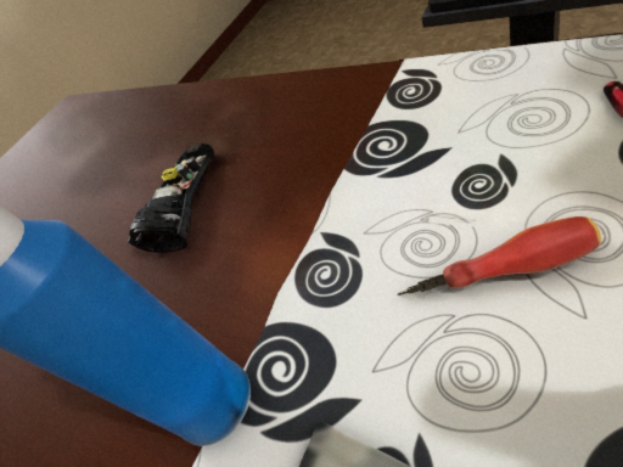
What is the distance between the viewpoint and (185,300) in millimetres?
343

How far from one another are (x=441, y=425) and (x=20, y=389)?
32.3 cm

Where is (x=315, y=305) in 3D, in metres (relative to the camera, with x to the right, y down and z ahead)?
(0.003, 0.049, 0.295)

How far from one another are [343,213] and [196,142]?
0.760 ft

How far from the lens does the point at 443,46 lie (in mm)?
1897

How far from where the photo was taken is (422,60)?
1.410 ft

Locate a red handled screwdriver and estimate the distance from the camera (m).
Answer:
(510, 255), 0.245 m

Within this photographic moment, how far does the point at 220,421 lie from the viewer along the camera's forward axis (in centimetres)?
24.9

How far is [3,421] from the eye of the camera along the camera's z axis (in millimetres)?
334

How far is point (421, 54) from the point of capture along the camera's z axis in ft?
6.311

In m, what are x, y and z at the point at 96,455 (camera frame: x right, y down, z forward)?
(-0.139, 0.144, 0.285)

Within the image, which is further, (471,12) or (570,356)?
(471,12)

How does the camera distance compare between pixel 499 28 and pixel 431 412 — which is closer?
pixel 431 412

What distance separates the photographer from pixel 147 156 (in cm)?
51.3

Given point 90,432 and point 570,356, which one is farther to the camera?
point 90,432

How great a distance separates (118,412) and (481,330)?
0.795 ft

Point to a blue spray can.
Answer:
(110, 325)

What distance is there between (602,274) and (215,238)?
277 millimetres

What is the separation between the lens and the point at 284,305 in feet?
1.001
